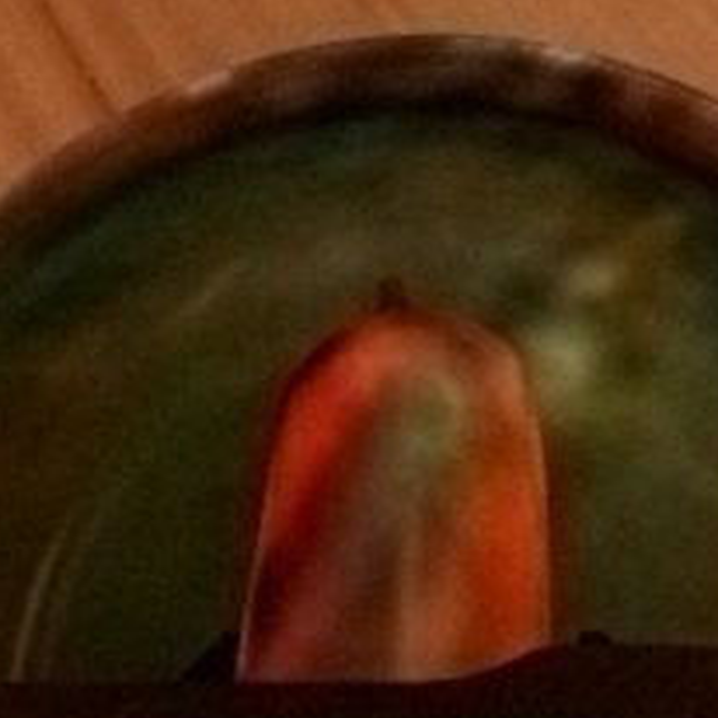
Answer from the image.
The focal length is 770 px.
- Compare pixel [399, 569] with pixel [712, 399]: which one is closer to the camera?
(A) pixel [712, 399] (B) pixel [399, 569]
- B
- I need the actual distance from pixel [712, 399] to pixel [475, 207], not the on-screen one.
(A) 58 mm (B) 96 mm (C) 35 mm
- A
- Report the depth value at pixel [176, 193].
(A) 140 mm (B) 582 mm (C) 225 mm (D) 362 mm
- A
